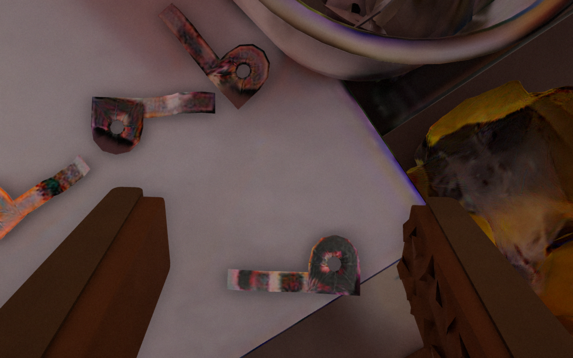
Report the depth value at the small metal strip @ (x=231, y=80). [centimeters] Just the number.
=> 9.7
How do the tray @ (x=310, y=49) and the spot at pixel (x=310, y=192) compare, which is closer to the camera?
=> tray @ (x=310, y=49)
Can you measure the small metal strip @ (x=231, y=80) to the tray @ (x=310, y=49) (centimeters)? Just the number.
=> 2.8
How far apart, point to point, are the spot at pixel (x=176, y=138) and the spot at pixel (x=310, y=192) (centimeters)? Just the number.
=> 3.0
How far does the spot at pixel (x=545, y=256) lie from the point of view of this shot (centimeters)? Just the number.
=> 69.7
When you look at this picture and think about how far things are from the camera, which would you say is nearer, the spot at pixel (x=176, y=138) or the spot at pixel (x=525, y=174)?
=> spot at pixel (x=176, y=138)
